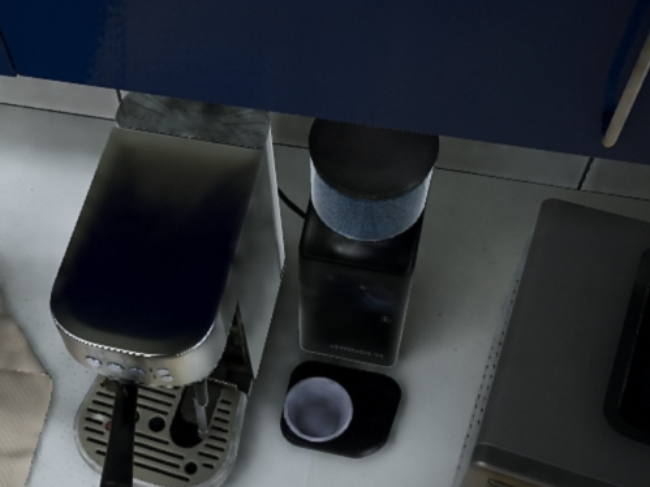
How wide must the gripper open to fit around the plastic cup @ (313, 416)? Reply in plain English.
The span of the plastic cup @ (313, 416) from edge to edge is 7.6cm.

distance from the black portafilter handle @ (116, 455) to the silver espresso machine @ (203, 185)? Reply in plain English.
The distance of the black portafilter handle @ (116, 455) from the silver espresso machine @ (203, 185) is about 27.2cm.

